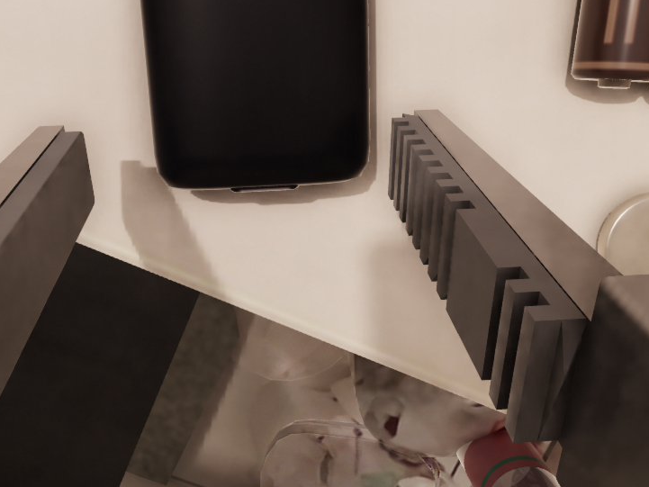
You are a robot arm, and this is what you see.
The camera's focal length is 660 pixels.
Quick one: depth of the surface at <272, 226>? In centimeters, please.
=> 12.5
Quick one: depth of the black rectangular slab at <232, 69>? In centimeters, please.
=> 9.8
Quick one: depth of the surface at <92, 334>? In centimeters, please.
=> 58.2
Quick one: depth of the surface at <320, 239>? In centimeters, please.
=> 12.7
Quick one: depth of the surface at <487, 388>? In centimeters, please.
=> 13.7
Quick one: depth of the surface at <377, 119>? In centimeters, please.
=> 12.2
